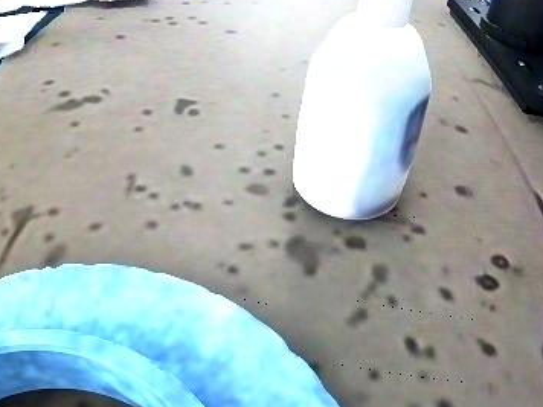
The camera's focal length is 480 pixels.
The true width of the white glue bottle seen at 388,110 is 4.1 cm.
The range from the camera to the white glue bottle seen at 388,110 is 14.1 cm.
